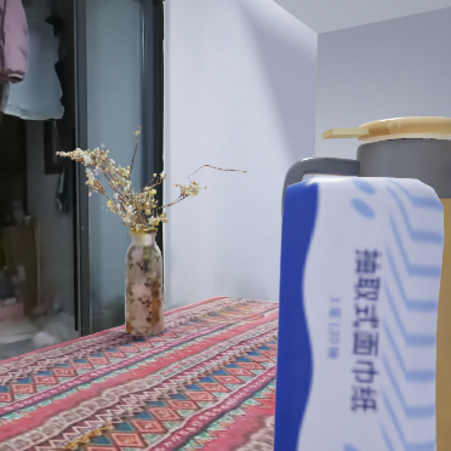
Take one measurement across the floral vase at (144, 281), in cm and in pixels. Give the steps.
Real span ≈ 6.4 cm
Edge pixels: (126, 281), (162, 281)
Span in pixels = 162 - 126 = 36 px
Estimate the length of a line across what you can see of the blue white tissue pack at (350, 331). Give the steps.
Real span ≈ 7.6 cm
Edge pixels: (277, 329), (436, 334)
Span in pixels = sqrt((436 - 277)^2 + (334 - 329)^2) = 159 px
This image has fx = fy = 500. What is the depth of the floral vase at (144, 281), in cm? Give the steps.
Distance = focal length * real span / span in pixels = 500 * 6.4 / 36 = 88.9 cm
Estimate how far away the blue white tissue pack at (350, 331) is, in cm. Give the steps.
Distance = focal length * real span / span in pixels = 500 * 7.6 / 159 = 23.9 cm
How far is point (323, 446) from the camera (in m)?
0.238
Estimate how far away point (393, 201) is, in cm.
23.9
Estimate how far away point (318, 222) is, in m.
0.244
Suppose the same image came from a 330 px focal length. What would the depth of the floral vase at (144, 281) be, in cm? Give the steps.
Distance = focal length * real span / span in pixels = 330 * 6.4 / 36 = 58.7 cm
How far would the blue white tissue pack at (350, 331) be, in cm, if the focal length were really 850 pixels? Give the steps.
Distance = focal length * real span / span in pixels = 850 * 7.6 / 159 = 40.6 cm
